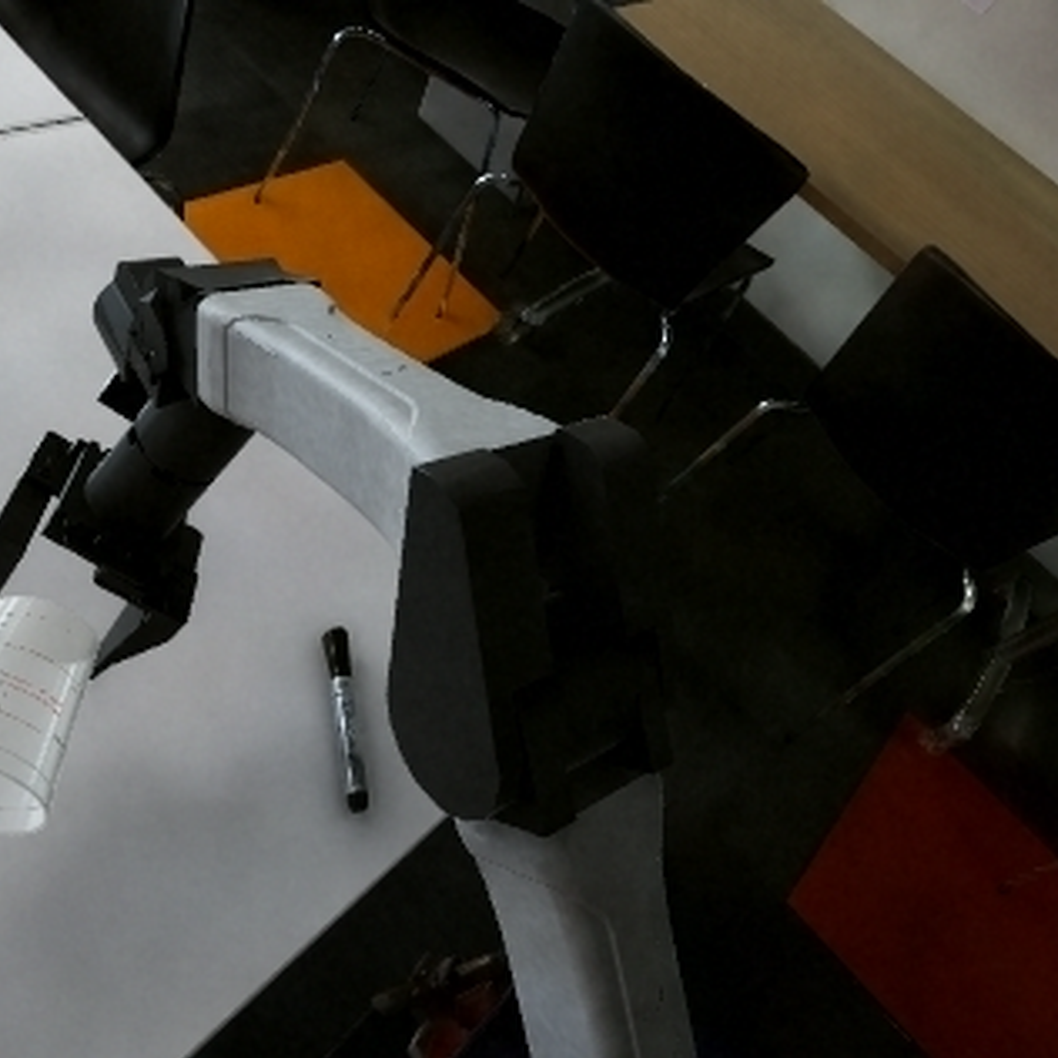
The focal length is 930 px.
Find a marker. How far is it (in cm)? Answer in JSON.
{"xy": [346, 694], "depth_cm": 68.0}
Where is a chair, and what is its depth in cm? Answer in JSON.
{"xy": [694, 169], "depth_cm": 143.0}
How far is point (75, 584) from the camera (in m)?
0.674
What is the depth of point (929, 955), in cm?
164.4
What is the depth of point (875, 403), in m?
1.491
